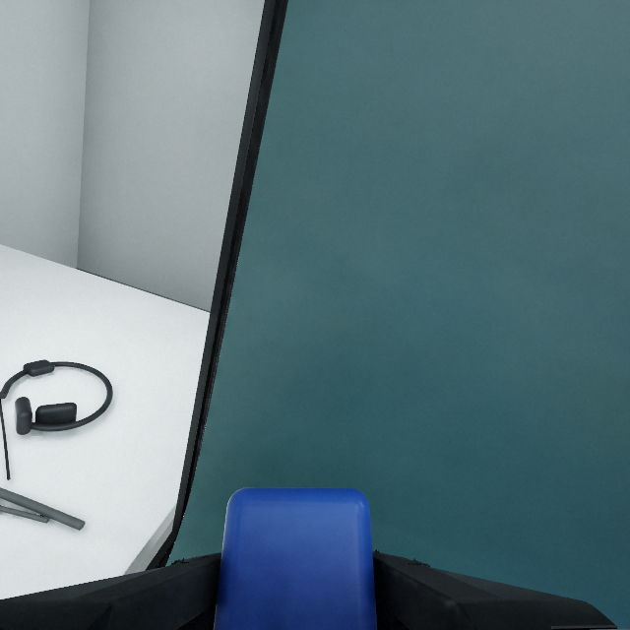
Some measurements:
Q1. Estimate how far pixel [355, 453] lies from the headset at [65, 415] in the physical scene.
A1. About 415 millimeters

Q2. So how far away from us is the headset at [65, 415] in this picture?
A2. About 477 millimeters

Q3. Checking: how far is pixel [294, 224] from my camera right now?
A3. About 242 millimeters

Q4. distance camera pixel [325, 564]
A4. About 103 millimeters

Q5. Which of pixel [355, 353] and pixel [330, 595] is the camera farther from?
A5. Pixel [355, 353]

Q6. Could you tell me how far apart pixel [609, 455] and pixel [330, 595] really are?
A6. About 237 millimeters

